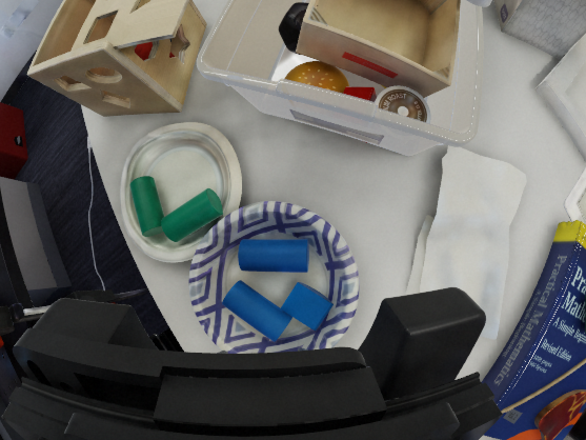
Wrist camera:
A grasp on the blue cylinder block seen at column 283, row 251 requires a jaw opening of about 0.029 m.
The longest side of the blue cylinder block seen at column 283, row 251 is approximately 0.062 m.
The distance between the lens and the book seen at column 563, row 279 is 0.167 m.
